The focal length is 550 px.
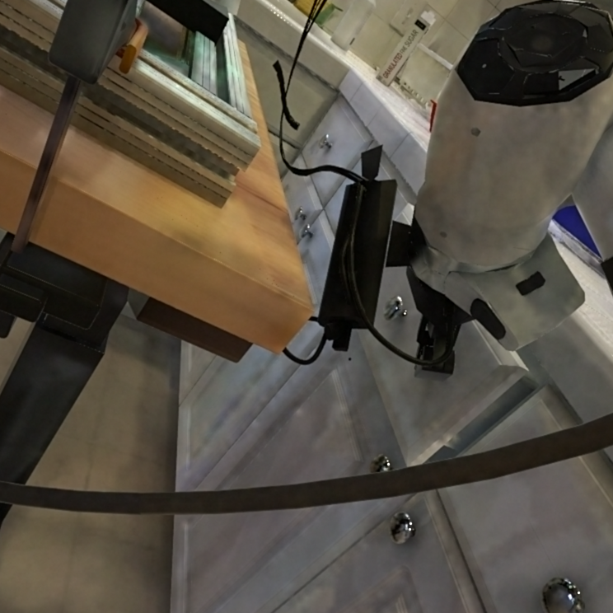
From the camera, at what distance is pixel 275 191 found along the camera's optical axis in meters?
0.362

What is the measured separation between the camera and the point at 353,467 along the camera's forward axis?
0.680 meters

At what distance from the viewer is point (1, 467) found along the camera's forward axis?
65.9 cm

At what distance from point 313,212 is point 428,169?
781 millimetres

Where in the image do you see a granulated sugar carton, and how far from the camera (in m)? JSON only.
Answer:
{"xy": [400, 54], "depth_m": 1.450}

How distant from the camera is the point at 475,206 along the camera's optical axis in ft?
1.072

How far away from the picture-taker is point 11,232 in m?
0.219

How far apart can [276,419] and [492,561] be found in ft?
1.544

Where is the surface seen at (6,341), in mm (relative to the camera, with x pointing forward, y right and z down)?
(1288, -721, 84)

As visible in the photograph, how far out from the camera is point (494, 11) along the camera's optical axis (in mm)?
1829

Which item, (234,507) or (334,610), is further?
(334,610)

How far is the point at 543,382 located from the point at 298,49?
1.255ft

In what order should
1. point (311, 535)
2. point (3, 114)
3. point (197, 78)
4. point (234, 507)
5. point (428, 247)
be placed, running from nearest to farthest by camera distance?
1. point (234, 507)
2. point (3, 114)
3. point (197, 78)
4. point (428, 247)
5. point (311, 535)

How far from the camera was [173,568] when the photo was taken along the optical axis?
97.8 cm

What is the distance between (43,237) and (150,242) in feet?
0.140

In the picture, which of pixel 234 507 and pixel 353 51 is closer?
pixel 234 507

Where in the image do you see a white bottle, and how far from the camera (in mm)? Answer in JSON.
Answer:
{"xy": [341, 33], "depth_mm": 1546}

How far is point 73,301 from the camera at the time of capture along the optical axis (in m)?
0.215

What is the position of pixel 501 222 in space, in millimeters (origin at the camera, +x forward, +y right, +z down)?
(332, 113, -48)
